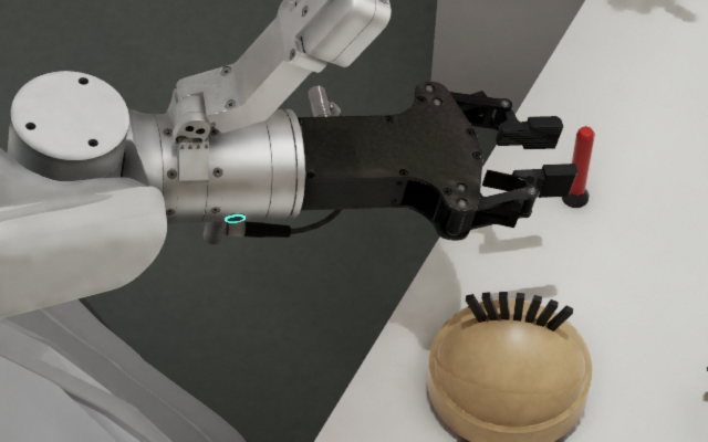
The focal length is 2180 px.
Q: Out of pixel (545,309) and pixel (649,104), which one is the farther away?
A) pixel (649,104) B) pixel (545,309)
A: A) pixel (649,104)
Q: Straight-line distance, the eye at (479,389) to the plunger at (587,137)?
A) 4 inches B) 7 inches C) 2 inches
A: B) 7 inches
Q: Quick check: how far is pixel (0,170) from pixel (21,354)?
A) 30 inches B) 85 inches C) 51 inches
A: A) 30 inches
Q: What's the depth to the plunger at (587,137)?
A) 48 inches B) 34 inches
A: A) 48 inches
Q: From where the camera is, is the eye at (479,389) the more distant one compared to pixel (9,401)?
A) Yes B) No
A: B) No
